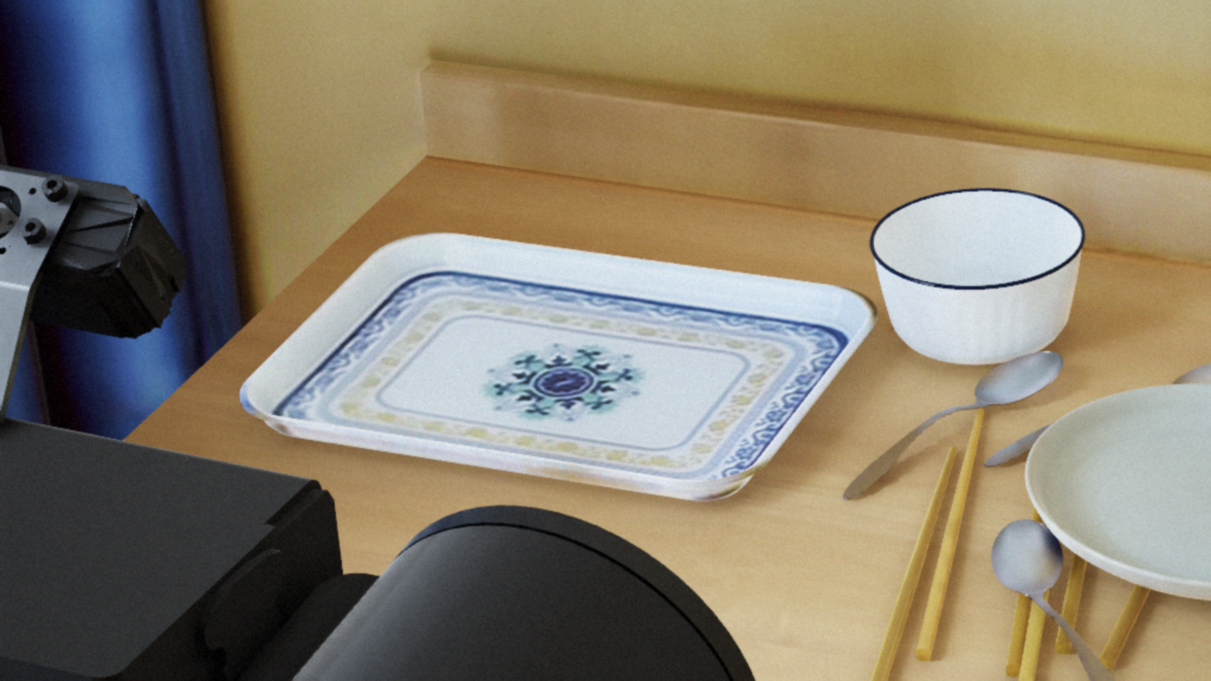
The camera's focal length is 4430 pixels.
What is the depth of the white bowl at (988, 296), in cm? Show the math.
Physical size ≈ 10.7 cm
Opposite edges: (878, 276), (1077, 276)
Apparent size = 1077 − 878 = 199 px
Distance = focal length × physical size / apparent size = 4430 × 10.7 / 199 = 238.2 cm
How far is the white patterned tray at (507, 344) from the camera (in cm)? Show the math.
Physical size ≈ 29.7 cm
Opposite edges: (297, 328), (815, 400)
Apparent size = √((815 − 297)² + (400 − 328)²) = 523 px
Distance = focal length × physical size / apparent size = 4430 × 29.7 / 523 = 251.6 cm
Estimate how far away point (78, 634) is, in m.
1.158
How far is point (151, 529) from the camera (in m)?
1.203
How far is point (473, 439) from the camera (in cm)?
236.3
